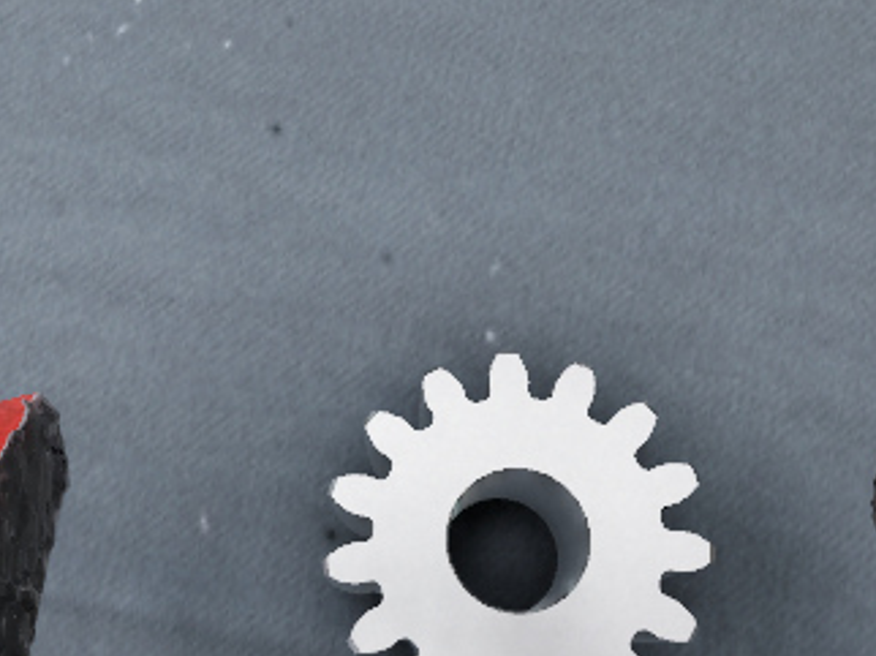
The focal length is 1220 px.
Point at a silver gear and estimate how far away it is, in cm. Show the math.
Pixel: (586, 499)
Opposite edges: (340, 547), (715, 547)
Size in pixels = 715 - 340 = 375 px
Actual size ~ 4.0 cm
Distance from the camera = focal length * actual size / size in pixels = 1220 * 4.0 / 375 = 13.0 cm
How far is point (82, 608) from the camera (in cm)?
15.6
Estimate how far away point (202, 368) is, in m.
0.163
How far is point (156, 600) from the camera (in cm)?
15.6
